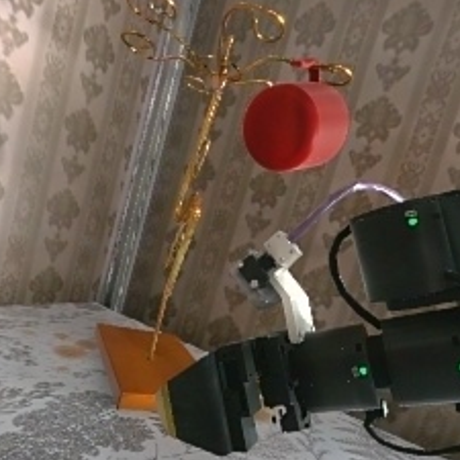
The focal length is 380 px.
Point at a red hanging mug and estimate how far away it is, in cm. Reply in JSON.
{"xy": [287, 121], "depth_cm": 32.5}
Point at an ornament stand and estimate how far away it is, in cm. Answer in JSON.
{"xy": [127, 371], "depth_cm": 42.6}
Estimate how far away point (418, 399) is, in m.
0.232
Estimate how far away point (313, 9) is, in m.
0.632
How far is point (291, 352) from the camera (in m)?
0.261
